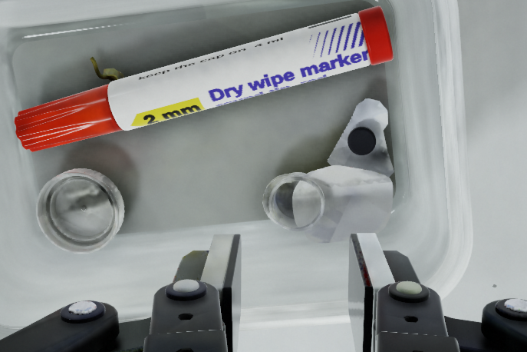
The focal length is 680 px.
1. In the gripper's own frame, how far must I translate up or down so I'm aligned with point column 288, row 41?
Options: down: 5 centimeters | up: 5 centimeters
up: 5 centimeters
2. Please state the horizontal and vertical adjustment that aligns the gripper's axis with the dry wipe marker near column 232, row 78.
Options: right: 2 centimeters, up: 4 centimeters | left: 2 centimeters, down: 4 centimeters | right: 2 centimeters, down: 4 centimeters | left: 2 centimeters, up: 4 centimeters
left: 2 centimeters, up: 4 centimeters
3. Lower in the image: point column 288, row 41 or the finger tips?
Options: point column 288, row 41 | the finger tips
the finger tips
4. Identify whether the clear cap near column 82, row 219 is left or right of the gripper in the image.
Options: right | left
left
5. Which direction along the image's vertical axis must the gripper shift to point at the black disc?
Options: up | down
up
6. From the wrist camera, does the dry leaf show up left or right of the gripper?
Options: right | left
left
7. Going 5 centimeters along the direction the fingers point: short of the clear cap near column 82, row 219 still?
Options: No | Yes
Yes
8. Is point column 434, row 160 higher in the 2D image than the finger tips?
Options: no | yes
yes
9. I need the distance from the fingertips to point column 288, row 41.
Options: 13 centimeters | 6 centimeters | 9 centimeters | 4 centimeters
9 centimeters
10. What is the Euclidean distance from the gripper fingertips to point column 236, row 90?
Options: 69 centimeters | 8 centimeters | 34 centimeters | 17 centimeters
8 centimeters
